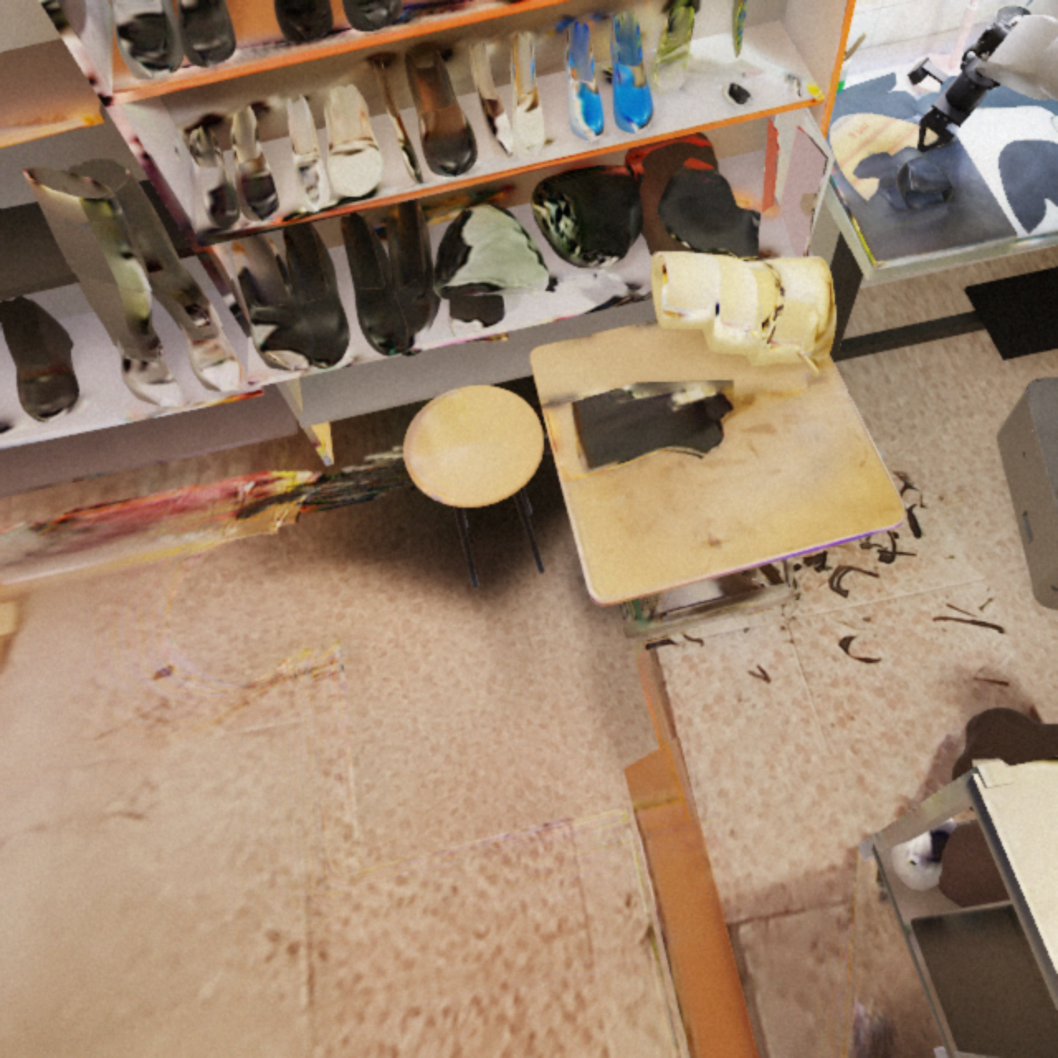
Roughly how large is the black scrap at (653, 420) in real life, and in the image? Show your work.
Real size: about 32.0 cm
Edge pixels: (573, 434), (733, 408)
Size in the image = sqrt((733 - 573)^2 + (434 - 408)^2) = 162 px
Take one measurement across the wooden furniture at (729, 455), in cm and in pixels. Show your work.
Real size: about 59.5 cm
Edge pixels: (563, 497), (862, 422)
Size in the image = sqrt((862 - 563)^2 + (497 - 422)^2) = 308 px
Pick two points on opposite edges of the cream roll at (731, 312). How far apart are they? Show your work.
Real size: about 35.6 cm
Edge pixels: (654, 310), (836, 317)
Size in the image = sqrt((836 - 654)^2 + (317 - 310)^2) = 182 px
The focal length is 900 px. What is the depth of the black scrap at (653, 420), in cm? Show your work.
Distance = focal length * real size / size in the image = 900 * 32.0 / 162 = 177.8 cm
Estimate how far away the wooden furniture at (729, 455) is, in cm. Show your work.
Distance = focal length * real size / size in the image = 900 * 59.5 / 308 = 173.9 cm
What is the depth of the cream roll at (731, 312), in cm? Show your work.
Distance = focal length * real size / size in the image = 900 * 35.6 / 182 = 176.0 cm
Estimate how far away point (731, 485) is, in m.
1.715
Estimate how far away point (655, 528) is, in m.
1.690
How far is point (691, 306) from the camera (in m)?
1.661
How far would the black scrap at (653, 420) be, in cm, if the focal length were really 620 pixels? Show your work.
Distance = focal length * real size / size in the image = 620 * 32.0 / 162 = 122.5 cm
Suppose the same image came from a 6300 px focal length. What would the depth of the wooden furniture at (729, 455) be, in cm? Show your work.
Distance = focal length * real size / size in the image = 6300 * 59.5 / 308 = 1217.0 cm
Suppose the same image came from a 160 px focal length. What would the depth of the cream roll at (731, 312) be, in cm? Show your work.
Distance = focal length * real size / size in the image = 160 * 35.6 / 182 = 31.3 cm
